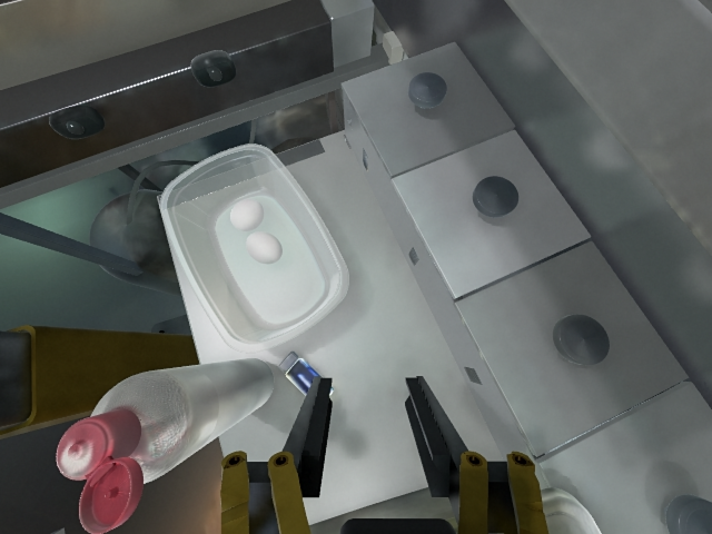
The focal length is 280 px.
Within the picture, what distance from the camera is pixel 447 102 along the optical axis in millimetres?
356

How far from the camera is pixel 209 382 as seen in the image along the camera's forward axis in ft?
0.67

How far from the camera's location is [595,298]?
28.7cm

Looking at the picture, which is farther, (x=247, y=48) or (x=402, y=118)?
(x=247, y=48)

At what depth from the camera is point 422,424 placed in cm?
14.0

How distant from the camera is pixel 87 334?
1.807 ft

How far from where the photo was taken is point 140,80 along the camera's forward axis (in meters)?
0.39

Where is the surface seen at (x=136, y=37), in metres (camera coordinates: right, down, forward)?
(-0.304, -0.318, 0.384)

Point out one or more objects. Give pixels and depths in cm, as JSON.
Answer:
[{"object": "white egg", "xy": [246, 218], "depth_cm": 38.1}, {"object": "translucent bottle", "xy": [169, 417], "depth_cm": 16.0}, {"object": "blue lighter", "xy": [298, 371], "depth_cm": 35.4}]

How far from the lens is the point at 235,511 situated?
0.09m

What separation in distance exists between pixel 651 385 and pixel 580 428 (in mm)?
84

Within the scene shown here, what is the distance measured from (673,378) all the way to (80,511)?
0.45 metres

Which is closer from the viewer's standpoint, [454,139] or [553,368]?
[553,368]

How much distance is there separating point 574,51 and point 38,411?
71.2cm

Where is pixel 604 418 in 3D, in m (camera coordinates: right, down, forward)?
(0.231, 0.141, 0.258)

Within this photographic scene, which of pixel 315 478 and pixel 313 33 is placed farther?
pixel 313 33

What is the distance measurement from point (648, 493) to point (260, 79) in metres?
0.68

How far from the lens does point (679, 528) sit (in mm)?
212
